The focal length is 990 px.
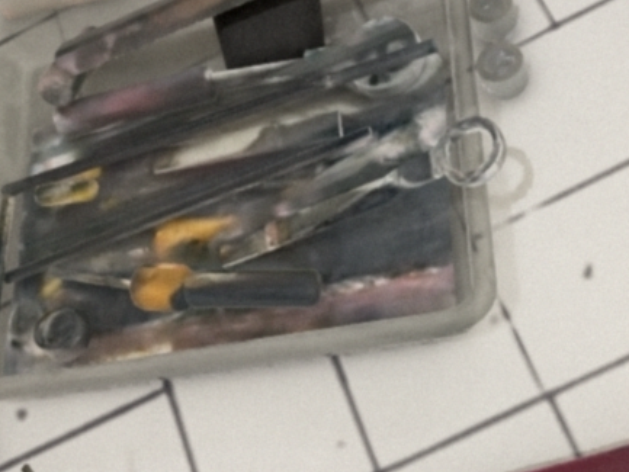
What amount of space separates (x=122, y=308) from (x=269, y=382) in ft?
0.33

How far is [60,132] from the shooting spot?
641 millimetres

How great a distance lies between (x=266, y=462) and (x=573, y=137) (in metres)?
0.25

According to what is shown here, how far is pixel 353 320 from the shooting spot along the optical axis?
1.798 feet

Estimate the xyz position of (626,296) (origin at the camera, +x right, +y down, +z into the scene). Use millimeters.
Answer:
(167, 33, 519)

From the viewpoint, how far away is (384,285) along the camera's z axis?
552 millimetres

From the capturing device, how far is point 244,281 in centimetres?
55.2

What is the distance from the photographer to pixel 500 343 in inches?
21.01

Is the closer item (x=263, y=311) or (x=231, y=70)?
(x=263, y=311)

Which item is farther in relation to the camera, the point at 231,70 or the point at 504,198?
the point at 231,70

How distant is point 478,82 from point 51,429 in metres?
0.33

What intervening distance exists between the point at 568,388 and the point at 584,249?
0.08 meters

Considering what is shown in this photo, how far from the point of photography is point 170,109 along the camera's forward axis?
2.044 ft

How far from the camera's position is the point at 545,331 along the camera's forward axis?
52.8 cm

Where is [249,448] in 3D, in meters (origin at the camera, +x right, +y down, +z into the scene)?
(-0.037, 0.120, 0.562)

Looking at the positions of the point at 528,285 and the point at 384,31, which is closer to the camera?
the point at 528,285

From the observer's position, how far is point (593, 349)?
51.6cm
